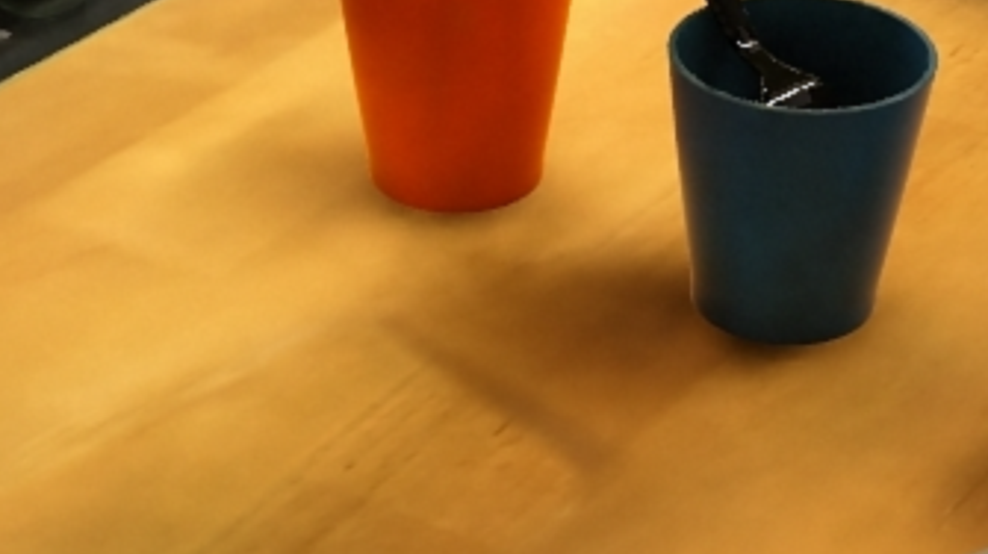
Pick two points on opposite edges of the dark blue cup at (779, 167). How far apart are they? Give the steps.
True size ~ 6.7 cm
Opposite edges: (678, 167), (911, 167)
Size in the image = 911 - 678 = 233 px
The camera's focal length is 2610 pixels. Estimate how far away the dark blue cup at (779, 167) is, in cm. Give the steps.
Distance from the camera = focal length * true size / size in the image = 2610 * 6.7 / 233 = 75.1 cm
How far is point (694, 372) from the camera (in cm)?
76.5
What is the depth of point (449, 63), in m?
0.80
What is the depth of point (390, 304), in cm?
79.3
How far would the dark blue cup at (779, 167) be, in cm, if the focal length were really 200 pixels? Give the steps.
Distance from the camera = focal length * true size / size in the image = 200 * 6.7 / 233 = 5.8 cm
